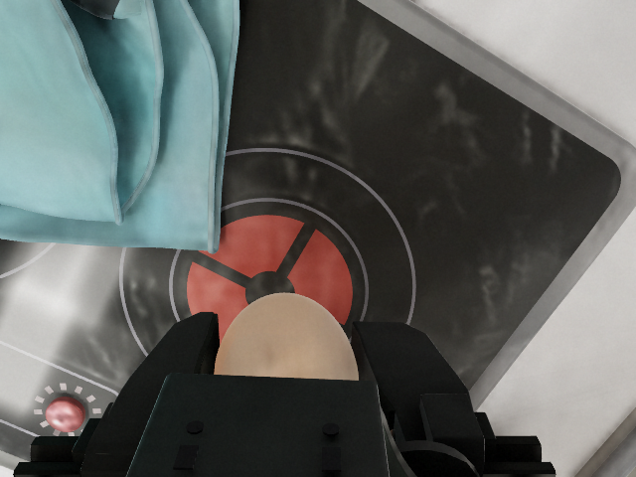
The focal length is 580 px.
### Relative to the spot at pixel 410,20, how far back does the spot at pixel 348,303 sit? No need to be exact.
0.03 meters

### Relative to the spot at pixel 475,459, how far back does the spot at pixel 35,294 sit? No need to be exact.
0.08 meters

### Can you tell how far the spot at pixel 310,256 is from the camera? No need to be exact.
0.18 meters

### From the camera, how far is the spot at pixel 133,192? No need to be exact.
0.16 meters

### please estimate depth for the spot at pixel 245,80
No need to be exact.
0.16 meters

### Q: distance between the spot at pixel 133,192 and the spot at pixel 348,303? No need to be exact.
0.07 meters

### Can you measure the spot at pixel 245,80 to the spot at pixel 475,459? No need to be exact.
0.11 meters

